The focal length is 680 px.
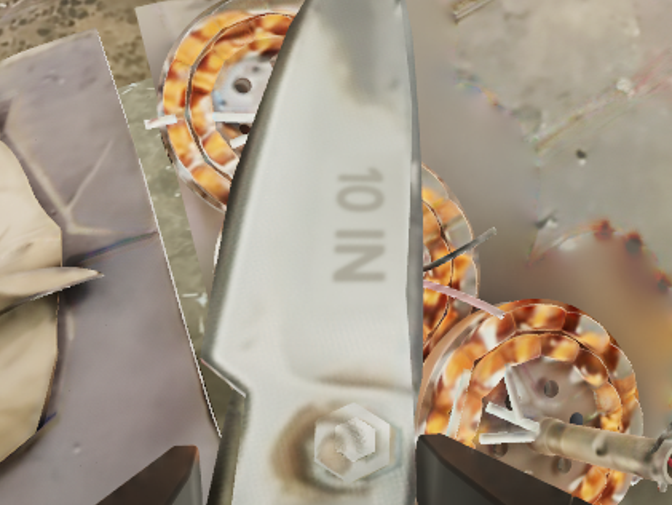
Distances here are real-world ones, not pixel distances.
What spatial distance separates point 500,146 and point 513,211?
0.136 ft

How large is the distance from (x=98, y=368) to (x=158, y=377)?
29mm

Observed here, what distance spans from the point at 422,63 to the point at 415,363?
319 mm

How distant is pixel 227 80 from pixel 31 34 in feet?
4.430

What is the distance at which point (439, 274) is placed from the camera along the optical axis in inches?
12.06

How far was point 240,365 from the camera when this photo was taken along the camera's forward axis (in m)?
0.110

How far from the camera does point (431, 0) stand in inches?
16.64

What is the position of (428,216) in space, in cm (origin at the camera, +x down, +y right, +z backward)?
(-1.7, 4.2, -30.7)

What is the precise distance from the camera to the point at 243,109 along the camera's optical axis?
32.7 centimetres

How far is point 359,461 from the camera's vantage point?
10.2cm

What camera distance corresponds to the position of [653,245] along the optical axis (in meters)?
0.381

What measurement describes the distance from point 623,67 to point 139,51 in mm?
1225

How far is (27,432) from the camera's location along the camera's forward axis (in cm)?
26.8

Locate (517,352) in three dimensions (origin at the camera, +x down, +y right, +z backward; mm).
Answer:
(42, 80, -287)

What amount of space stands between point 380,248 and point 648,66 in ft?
1.295

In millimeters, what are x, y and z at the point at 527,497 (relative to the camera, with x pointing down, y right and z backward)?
(30, 25, -78)

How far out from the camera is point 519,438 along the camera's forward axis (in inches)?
11.03

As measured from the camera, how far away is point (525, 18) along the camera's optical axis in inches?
16.83
